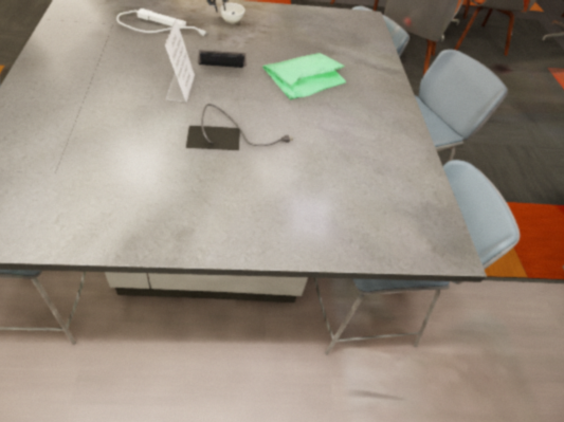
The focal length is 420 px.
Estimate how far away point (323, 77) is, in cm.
196.4
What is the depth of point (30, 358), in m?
2.010
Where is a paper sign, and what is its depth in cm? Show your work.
Location: (175, 43)
Opposite edges: (179, 28), (180, 101)
Apparent span = sqrt((180 - 179)^2 + (101 - 28)^2) = 73 px
Actual span ≈ 29.2 cm
Distance from the camera = focal length * actual span / apparent span = 420 * 29.2 / 73 = 168.0 cm
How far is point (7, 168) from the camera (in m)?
1.462
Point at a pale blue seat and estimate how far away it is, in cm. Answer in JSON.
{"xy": [474, 94], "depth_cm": 231.5}
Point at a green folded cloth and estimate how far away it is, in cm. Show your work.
Location: (293, 75)
Opposite edges: (276, 82), (342, 67)
Apparent span = sqrt((342 - 276)^2 + (82 - 67)^2) = 68 px
Actual span ≈ 31.7 cm
Distance from the camera = focal length * actual span / apparent span = 420 * 31.7 / 68 = 195.8 cm
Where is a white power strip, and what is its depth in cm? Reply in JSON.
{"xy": [142, 12], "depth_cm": 215.6}
